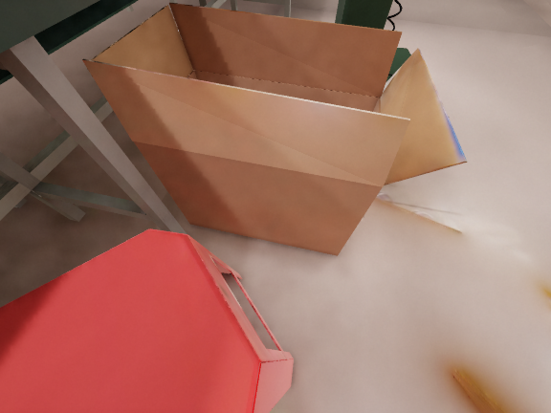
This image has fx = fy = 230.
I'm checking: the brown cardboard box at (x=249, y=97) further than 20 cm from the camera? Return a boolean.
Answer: True
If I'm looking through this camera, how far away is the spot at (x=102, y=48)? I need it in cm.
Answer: 170.6 cm.
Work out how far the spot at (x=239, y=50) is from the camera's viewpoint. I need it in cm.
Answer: 63.7 cm.
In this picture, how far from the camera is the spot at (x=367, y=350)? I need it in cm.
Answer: 67.9 cm.
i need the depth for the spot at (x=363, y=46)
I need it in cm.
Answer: 54.0 cm.
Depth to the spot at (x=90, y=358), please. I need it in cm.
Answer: 27.9 cm.
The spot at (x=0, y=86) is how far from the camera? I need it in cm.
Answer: 143.5 cm.
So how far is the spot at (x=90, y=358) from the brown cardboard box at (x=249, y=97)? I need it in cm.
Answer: 41.7 cm.
